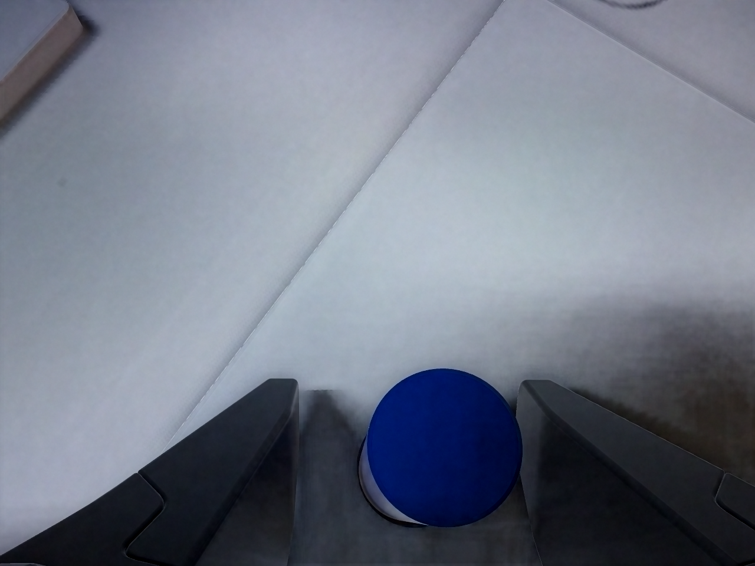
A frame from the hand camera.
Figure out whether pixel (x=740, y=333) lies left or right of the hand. right
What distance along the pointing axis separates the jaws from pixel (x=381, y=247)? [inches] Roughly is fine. 1
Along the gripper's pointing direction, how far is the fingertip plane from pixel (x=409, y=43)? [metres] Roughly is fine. 0.06
